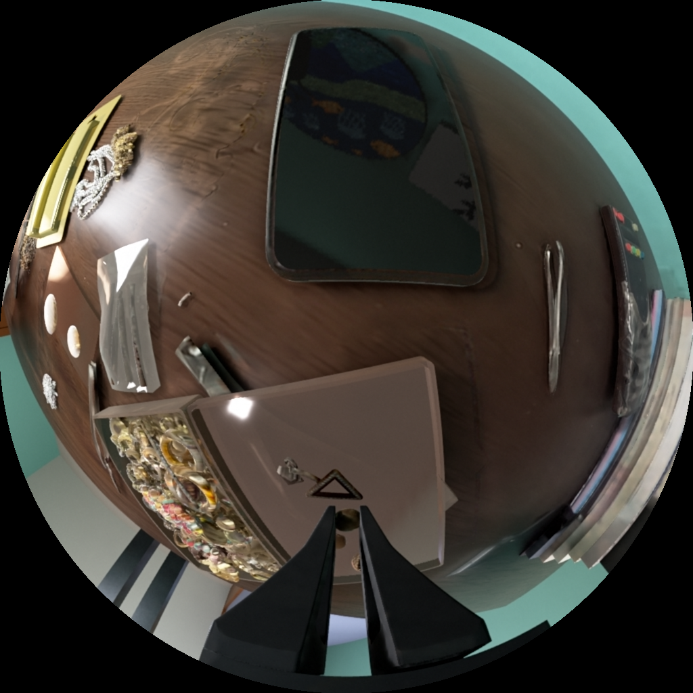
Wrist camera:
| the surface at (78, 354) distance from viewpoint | 8.4 centimeters. |
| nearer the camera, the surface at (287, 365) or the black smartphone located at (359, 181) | The black smartphone located at (359, 181). |
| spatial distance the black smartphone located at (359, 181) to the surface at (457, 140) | 4.9 centimeters. |
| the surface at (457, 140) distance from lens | 6.4 centimeters. |
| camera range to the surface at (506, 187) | 7.5 centimeters. |
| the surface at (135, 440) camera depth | 8.4 centimeters. |
